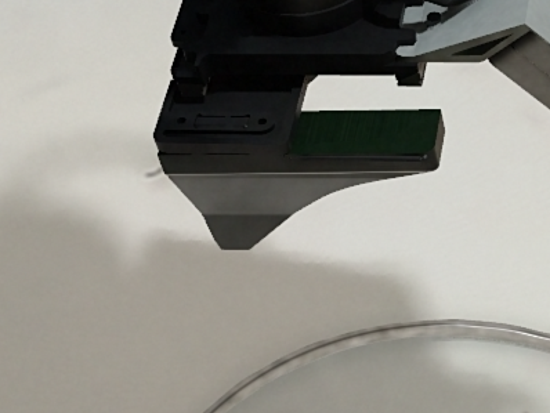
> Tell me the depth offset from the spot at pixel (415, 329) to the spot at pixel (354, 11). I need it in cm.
-27.9 centimeters
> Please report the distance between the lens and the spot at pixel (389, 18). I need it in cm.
63.3 centimeters
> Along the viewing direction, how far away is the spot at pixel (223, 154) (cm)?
63.6 centimeters
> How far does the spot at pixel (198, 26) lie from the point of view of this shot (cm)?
65.8 centimeters
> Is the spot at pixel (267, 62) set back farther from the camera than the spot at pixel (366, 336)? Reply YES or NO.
NO
